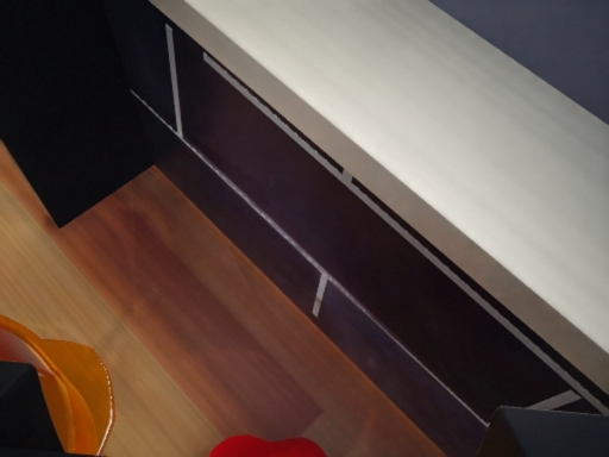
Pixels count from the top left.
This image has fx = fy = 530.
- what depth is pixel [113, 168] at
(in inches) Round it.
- Around 8 in
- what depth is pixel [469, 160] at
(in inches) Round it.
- Around 4 in
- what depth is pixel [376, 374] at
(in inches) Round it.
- Around 7 in
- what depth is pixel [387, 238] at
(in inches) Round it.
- Around 5 in
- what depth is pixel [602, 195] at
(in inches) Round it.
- Around 4 in
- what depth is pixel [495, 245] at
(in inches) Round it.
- Around 3 in
